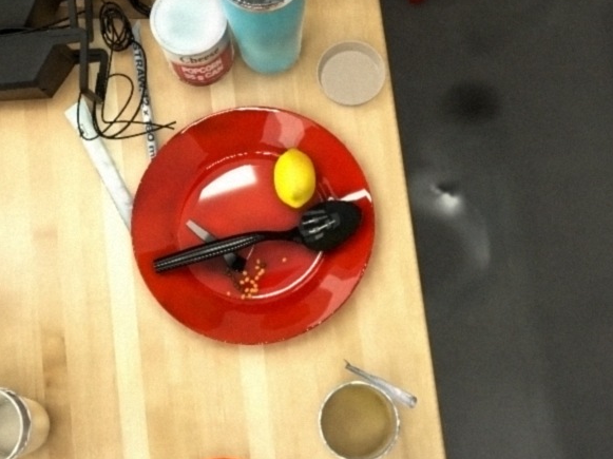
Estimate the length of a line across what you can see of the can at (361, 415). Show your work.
True size ≈ 8.6 cm
Edges: (340, 458), (381, 377)
Size in pixels = √((381 - 340)² + (458 - 377)²) = 91 px
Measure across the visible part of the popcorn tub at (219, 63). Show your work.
True size ≈ 7.1 cm
Edges: (172, 70), (234, 51)
Size in pixels = √((234 - 172)² + (70 - 51)²) = 65 px
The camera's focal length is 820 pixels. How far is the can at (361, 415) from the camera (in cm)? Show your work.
Depth = focal length × true size / size in pixels = 820 × 8.6 / 91 = 77.5 cm
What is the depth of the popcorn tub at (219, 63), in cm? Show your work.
Depth = focal length × true size / size in pixels = 820 × 7.1 / 65 = 89.6 cm
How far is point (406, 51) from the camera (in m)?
1.97
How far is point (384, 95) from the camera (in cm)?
91.0
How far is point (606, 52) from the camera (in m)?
1.96
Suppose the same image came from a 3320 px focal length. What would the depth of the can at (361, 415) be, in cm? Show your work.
Depth = focal length × true size / size in pixels = 3320 × 8.6 / 91 = 313.8 cm
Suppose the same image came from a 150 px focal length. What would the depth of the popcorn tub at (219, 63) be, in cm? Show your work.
Depth = focal length × true size / size in pixels = 150 × 7.1 / 65 = 16.4 cm
